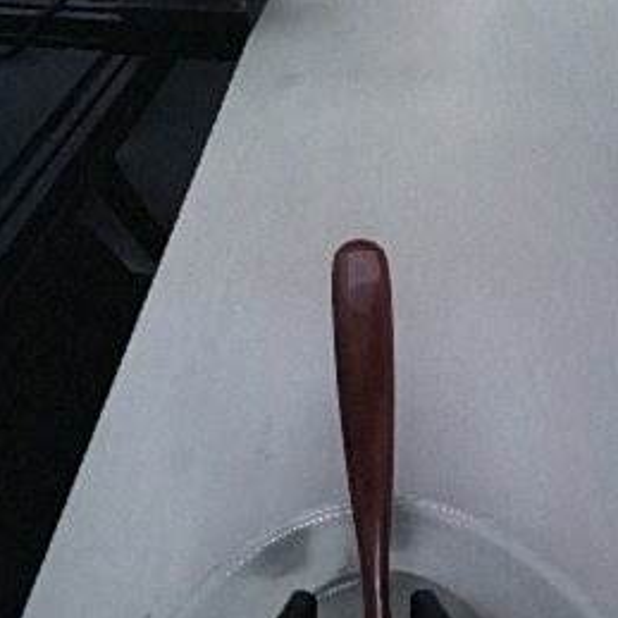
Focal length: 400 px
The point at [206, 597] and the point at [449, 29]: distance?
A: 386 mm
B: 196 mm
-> A
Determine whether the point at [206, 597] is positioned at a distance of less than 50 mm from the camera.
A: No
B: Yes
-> A
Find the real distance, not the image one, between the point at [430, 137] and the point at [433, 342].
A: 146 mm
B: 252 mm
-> A
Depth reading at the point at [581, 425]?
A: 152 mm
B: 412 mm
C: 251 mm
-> A
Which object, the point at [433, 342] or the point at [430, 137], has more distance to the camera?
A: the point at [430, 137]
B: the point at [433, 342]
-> A
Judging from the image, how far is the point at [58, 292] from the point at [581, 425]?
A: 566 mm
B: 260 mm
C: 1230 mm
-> A
